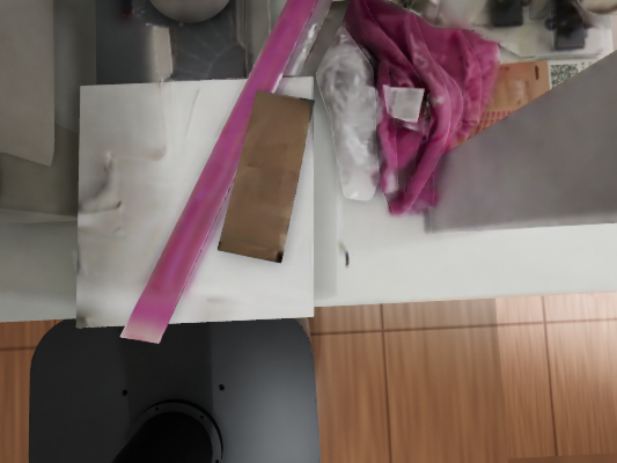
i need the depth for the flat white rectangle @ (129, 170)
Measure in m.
It's roughly 0.226 m from the lens.
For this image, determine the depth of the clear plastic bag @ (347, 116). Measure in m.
Roughly 0.264 m from the viewpoint.
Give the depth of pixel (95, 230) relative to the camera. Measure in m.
That's 0.222 m.
